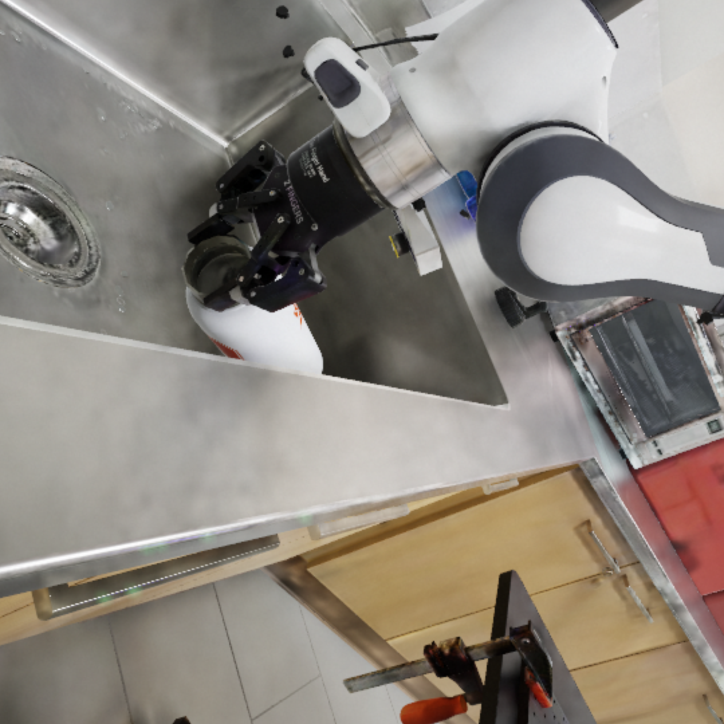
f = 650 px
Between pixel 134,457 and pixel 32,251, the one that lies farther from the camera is pixel 32,251.
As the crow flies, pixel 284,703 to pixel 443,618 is 45.8 centimeters.
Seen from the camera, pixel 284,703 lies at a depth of 148.8 centimeters.
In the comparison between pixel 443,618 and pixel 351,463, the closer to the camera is pixel 351,463.
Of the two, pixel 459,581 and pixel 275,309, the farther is pixel 459,581.
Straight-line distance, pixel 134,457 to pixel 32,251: 51.2 centimeters.
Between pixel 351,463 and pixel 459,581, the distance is 136.3 centimeters.
